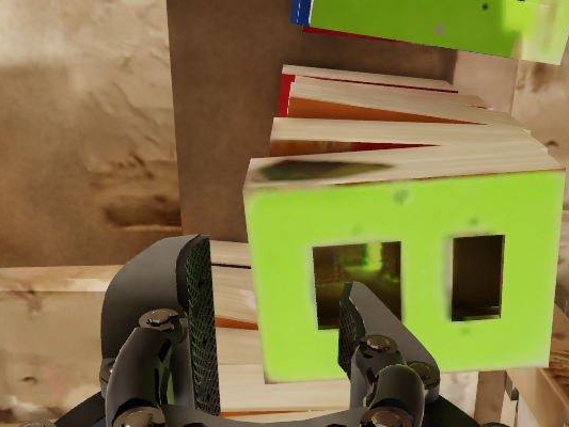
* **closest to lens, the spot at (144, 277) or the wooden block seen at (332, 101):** the spot at (144, 277)
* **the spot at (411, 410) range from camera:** 0.11 m
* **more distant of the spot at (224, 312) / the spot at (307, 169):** the spot at (224, 312)
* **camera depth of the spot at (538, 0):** 0.26 m
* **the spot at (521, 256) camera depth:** 0.22 m
